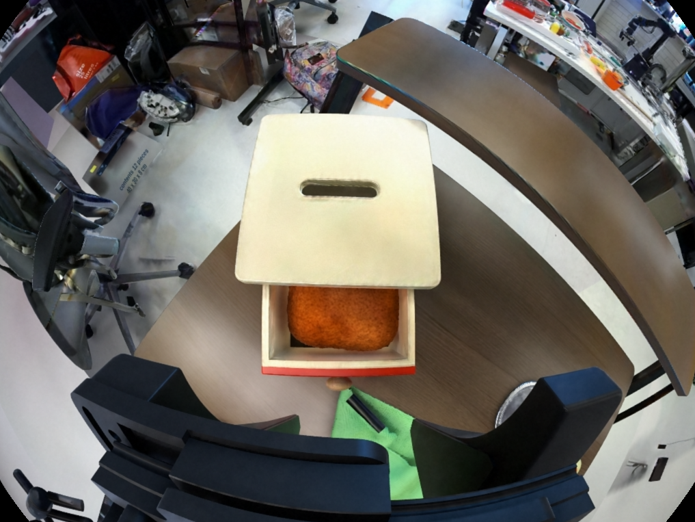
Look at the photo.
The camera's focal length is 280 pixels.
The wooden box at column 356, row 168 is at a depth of 21.3 cm.
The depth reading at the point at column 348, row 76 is 31.7 cm.
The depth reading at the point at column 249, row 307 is 29.4 cm.
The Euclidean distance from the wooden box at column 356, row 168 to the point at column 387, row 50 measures 14.9 cm.
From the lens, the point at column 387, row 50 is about 23.3 cm away.
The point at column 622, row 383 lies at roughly 27.2 cm from the camera.
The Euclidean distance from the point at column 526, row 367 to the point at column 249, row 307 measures 33.6 cm.
